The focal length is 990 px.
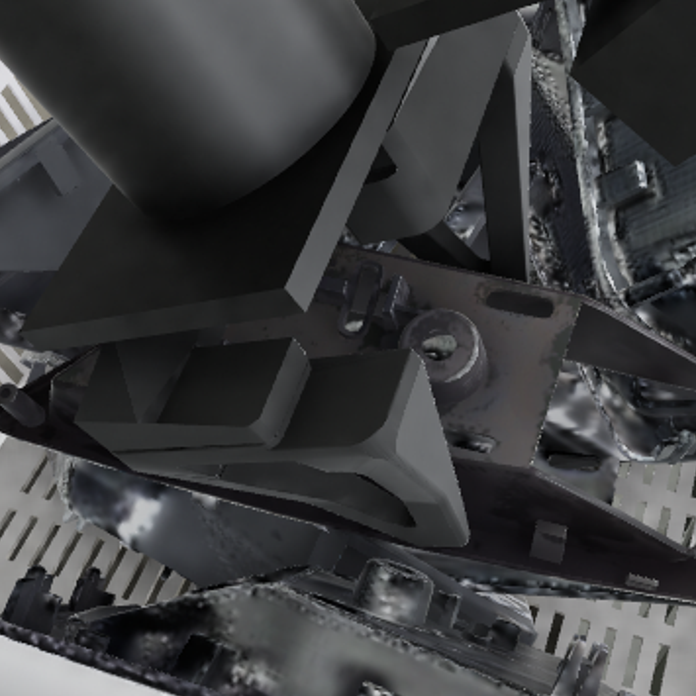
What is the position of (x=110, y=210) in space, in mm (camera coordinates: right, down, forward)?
(-47, -27, 202)

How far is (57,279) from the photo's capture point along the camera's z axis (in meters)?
0.194

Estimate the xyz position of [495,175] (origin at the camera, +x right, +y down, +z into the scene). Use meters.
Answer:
(0.036, -0.042, 0.241)

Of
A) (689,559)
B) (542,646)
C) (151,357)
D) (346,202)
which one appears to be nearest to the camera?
(346,202)

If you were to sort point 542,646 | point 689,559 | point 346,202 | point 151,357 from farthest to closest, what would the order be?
1. point 542,646
2. point 689,559
3. point 151,357
4. point 346,202

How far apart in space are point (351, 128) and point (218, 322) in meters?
0.040

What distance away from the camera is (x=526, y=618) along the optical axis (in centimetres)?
28.0

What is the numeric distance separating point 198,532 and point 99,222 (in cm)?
12.6

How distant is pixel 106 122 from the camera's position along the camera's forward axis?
0.168 m

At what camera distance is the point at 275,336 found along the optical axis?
244 mm

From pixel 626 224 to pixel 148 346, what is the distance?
0.139 m

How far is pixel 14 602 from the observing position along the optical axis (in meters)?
0.247

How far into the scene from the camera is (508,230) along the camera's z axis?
25.3cm

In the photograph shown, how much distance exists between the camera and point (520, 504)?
23.1 cm

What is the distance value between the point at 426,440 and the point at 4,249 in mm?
149

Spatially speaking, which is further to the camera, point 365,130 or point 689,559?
point 689,559

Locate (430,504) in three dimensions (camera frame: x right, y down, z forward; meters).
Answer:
(0.017, 0.033, 0.205)

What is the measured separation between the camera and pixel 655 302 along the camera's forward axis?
26.9 cm

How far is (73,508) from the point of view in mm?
312

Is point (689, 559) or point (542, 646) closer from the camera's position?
point (689, 559)

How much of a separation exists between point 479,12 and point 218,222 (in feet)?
0.185

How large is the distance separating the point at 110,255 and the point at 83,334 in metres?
0.017

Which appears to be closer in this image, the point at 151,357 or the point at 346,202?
the point at 346,202
